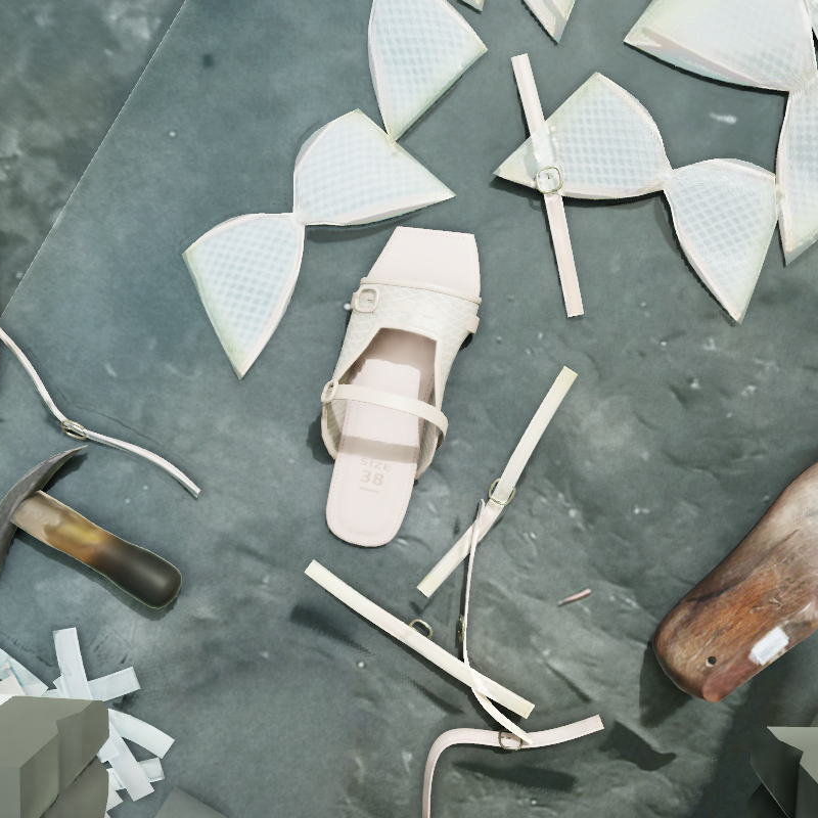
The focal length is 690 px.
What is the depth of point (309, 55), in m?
0.525
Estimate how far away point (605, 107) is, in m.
0.518
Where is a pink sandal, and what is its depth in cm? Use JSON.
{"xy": [392, 342], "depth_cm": 53.1}
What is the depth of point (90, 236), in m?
0.533
